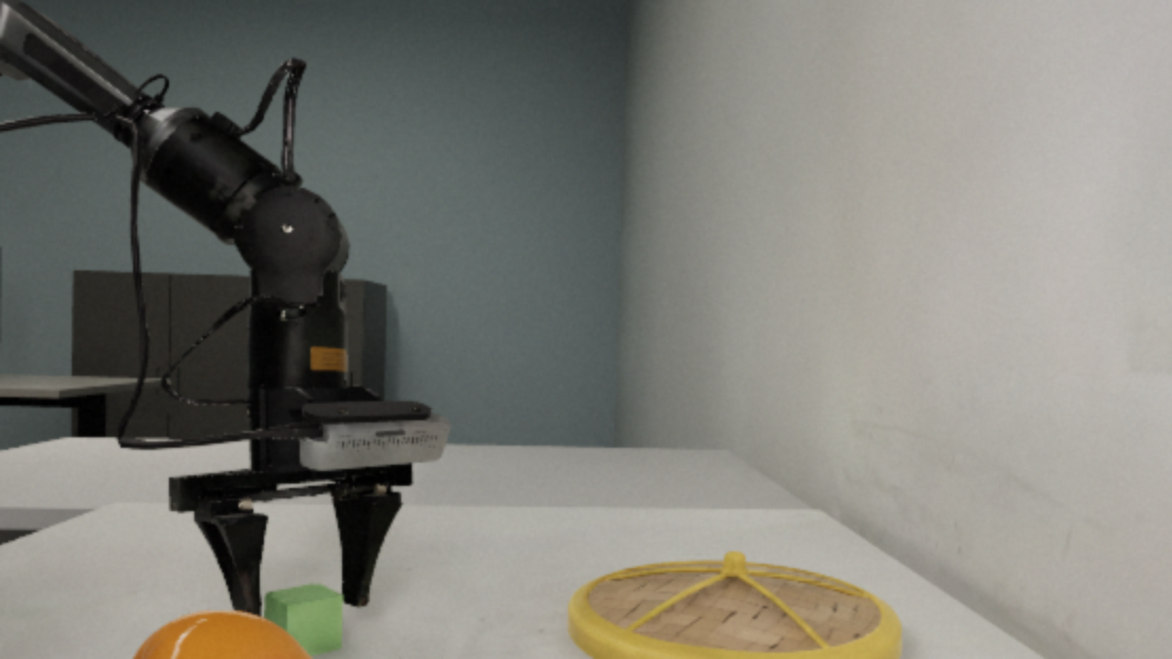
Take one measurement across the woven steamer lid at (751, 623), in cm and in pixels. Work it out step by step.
Real size ≈ 21.5 cm
Edge pixels: (568, 623), (901, 623)
Size in the image = 901 - 568 = 333 px
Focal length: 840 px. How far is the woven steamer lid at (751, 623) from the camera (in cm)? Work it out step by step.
Depth = focal length × real size / size in the image = 840 × 21.5 / 333 = 54.2 cm
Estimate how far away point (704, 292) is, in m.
1.918
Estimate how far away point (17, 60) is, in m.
0.489
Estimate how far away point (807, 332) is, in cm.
111.2
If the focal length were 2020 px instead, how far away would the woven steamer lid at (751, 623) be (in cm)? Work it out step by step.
Depth = focal length × real size / size in the image = 2020 × 21.5 / 333 = 130.4 cm
